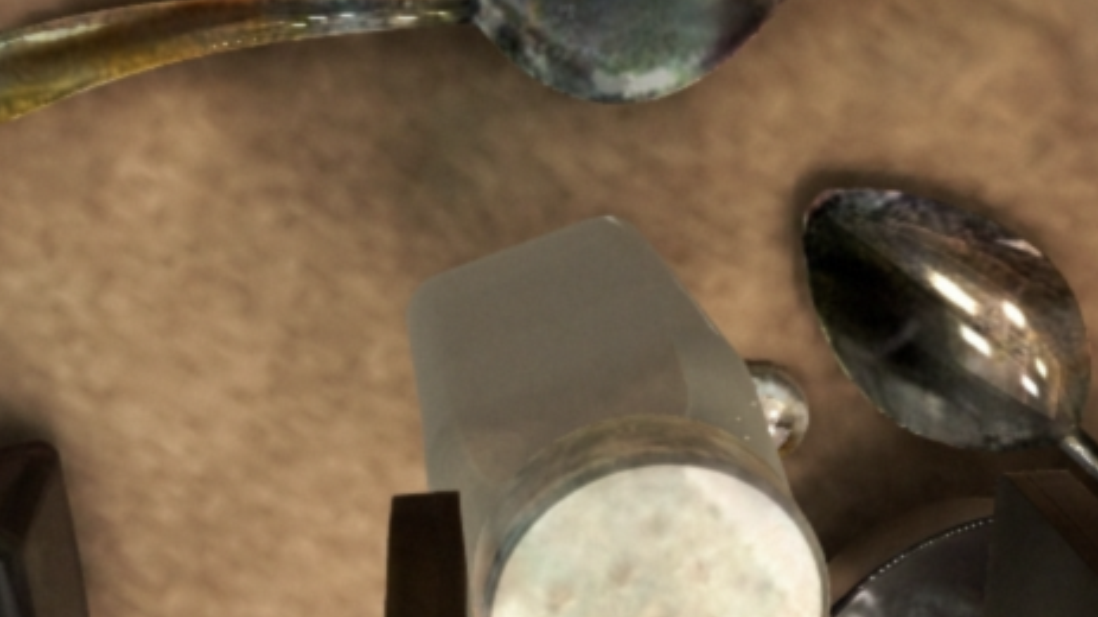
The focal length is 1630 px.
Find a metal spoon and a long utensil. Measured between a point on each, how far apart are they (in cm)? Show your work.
Metal spoon: pixel (949, 321), depth ≈ 28.2 cm
Long utensil: pixel (662, 32), depth ≈ 25.9 cm
Gap across the image ≈ 6.9 cm
Depth gap = 28.2 - 25.9 = 2.3 cm
Straight-line distance = √(gap across the image² + depth gap²) = √(6.9² + 2.3²) = 7.3 cm
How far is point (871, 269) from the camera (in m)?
0.28
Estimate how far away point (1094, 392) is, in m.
0.29
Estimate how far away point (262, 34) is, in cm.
25.1
